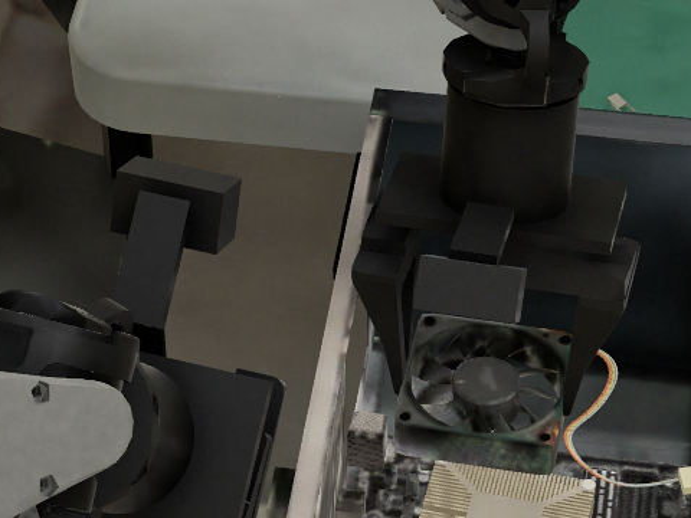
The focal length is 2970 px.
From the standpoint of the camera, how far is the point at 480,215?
124.3 cm

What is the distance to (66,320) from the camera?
0.970 metres

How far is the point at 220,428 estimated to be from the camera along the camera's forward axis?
42.91 inches

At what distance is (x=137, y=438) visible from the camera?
102.8cm

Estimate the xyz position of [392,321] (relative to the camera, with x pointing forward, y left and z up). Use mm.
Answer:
(1302, -21, -27)

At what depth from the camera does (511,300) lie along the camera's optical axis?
3.950 feet

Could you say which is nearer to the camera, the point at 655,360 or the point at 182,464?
the point at 182,464

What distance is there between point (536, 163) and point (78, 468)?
0.374 meters

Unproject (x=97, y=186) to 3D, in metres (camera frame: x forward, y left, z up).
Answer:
(2.049, 0.172, 0.050)

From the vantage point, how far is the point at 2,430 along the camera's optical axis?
0.923 m

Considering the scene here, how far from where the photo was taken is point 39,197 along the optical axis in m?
2.041

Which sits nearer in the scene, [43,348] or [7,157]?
[43,348]

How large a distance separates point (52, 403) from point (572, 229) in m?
0.390

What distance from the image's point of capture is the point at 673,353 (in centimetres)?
153.1

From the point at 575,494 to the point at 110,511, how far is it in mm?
378

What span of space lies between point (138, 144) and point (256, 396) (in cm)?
96.1

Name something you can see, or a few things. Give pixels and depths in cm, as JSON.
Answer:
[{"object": "small black fan", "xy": [465, 402], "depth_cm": 133.1}]

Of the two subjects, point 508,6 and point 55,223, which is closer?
point 508,6
